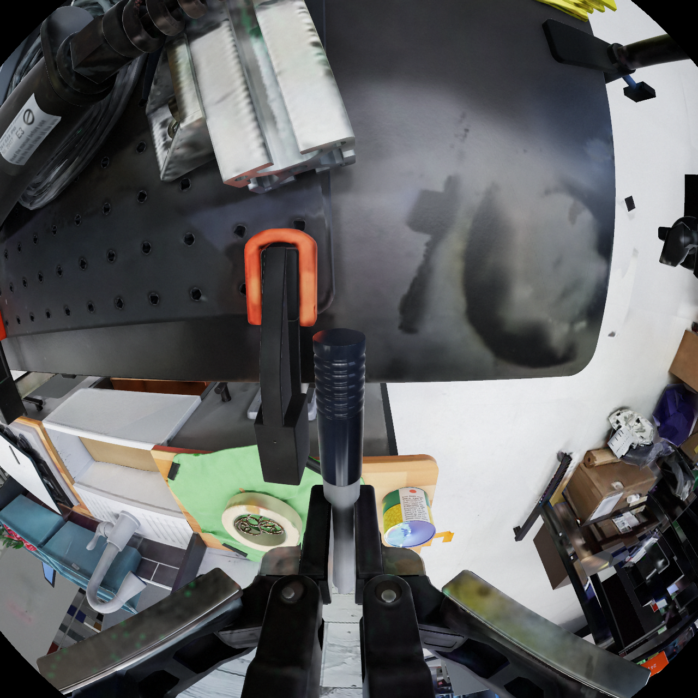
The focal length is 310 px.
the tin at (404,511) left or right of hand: Right
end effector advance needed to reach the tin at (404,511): 17 cm
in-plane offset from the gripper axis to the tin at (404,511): 7 cm to the right and 20 cm down
